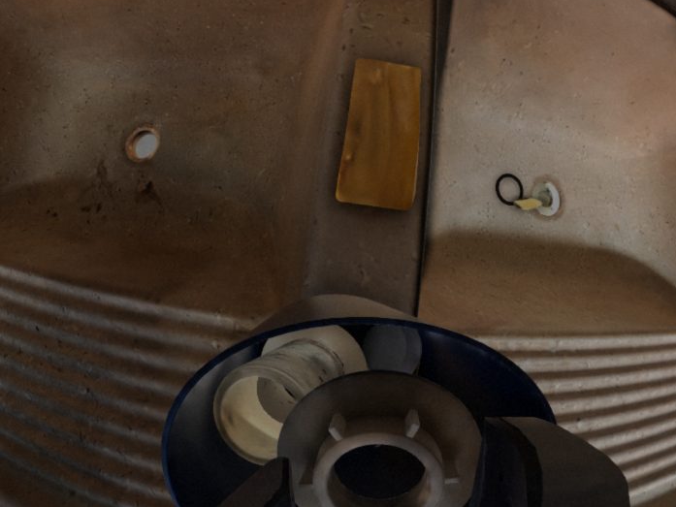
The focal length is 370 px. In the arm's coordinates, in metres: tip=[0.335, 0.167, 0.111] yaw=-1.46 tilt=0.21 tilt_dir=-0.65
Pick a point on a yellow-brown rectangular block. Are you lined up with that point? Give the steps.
Yellow-brown rectangular block: at (382, 96)
Spot straight below the gripper: (355, 405)
Error right in the image ≈ 0.023 m
Error up in the image ≈ 0.167 m
Image right, in the arm's axes = (cos(yaw), sin(yaw)) = (cos(-1.46), sin(-1.46)) = (0.111, -0.994)
Image up, in the arm's axes = (-sin(yaw), cos(yaw)) = (0.994, 0.111)
Move = error right · image right + error up · image up = 0.023 · (0.111, -0.994) + 0.167 · (0.994, 0.111) = (0.169, -0.004) m
Goal = tip + move = (0.335, 0.167) + (0.169, -0.004) = (0.504, 0.163) m
Length of the move = √(0.169² + (-0.004)²) = 0.169 m
Lined up (within 0.02 m)? 0.169 ≥ 0.02, so no
